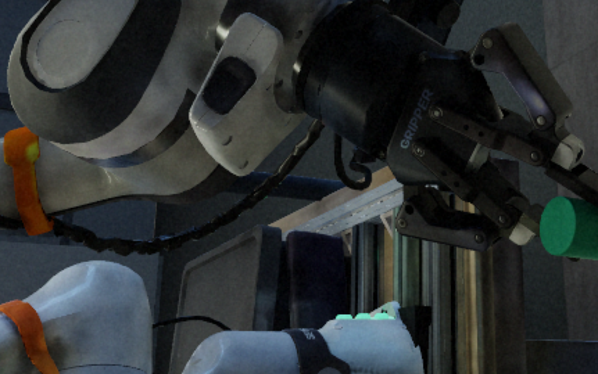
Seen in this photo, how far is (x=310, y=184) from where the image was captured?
53.92 inches

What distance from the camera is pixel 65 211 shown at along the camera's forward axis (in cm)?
61.4

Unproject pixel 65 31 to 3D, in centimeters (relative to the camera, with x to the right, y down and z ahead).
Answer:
(-12.3, -8.5, 47.1)

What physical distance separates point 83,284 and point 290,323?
35.6 cm

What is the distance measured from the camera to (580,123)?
75.29 inches

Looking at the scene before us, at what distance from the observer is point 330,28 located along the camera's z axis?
1.442ft

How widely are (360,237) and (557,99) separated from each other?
0.768 metres

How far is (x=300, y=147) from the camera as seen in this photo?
658 mm

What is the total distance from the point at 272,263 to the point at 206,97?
0.727 meters

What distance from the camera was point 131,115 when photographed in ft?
1.545

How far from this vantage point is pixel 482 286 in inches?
36.94

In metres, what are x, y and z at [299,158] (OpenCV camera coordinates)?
(0.001, -0.023, 0.662)

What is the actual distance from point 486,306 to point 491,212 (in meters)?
0.532

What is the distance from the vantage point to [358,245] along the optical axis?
117.4 cm

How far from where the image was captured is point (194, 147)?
1.748 ft

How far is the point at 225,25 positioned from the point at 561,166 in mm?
198

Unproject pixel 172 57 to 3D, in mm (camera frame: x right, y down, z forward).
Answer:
(-68, -73, 476)
